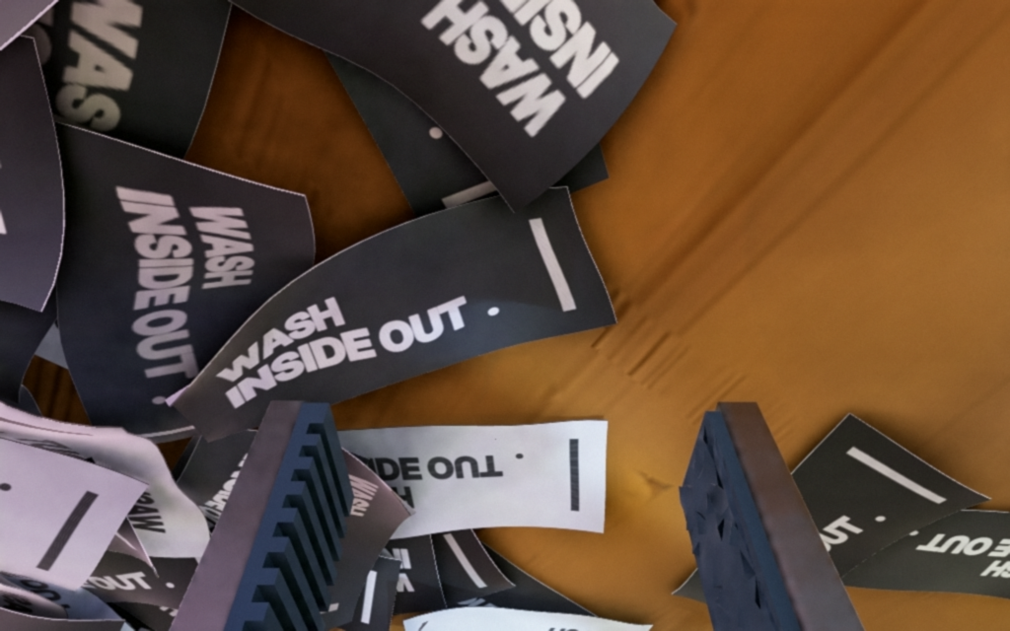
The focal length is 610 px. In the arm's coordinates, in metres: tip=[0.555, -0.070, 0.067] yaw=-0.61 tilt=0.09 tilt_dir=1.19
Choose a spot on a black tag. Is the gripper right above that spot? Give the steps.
Black tag: pixel (877, 499)
Where the gripper would land: (515, 306)
Gap right in the image ≈ 0.097 m
Gap up in the image ≈ -0.058 m
Image right, in the arm's axes = (cos(yaw), sin(yaw)) = (cos(-0.61), sin(-0.61)) = (0.820, -0.573)
Image up, in the arm's axes = (-sin(yaw), cos(yaw)) = (0.573, 0.820)
Move = gap right × image right + gap up × image up = 0.097 × (0.820, -0.573) + (-0.058) × (0.573, 0.820) = (0.046, -0.103) m
Target = tip + move = (0.555, -0.070) + (0.046, -0.103) = (0.601, -0.173) m
Length of the move = √(0.046² + (-0.103)²) = 0.113 m
Lined up (within 0.02 m)? 0.113 ≥ 0.02, so no
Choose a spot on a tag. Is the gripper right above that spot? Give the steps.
Tag: pixel (53, 495)
Where the gripper would land: (515, 306)
Gap right in the image ≈ -0.093 m
Gap up in the image ≈ -0.025 m
Image right, in the arm's axes = (cos(yaw), sin(yaw)) = (cos(-0.61), sin(-0.61)) = (0.820, -0.573)
Image up, in the arm's axes = (-sin(yaw), cos(yaw)) = (0.573, 0.820)
Move = gap right × image right + gap up × image up = -0.093 × (0.820, -0.573) + (-0.025) × (0.573, 0.820) = (-0.091, 0.033) m
Target = tip + move = (0.555, -0.070) + (-0.091, 0.033) = (0.464, -0.037) m
Length of the move = √((-0.091)² + 0.033²) = 0.097 m
Lined up (within 0.02 m)? 0.097 ≥ 0.02, so no
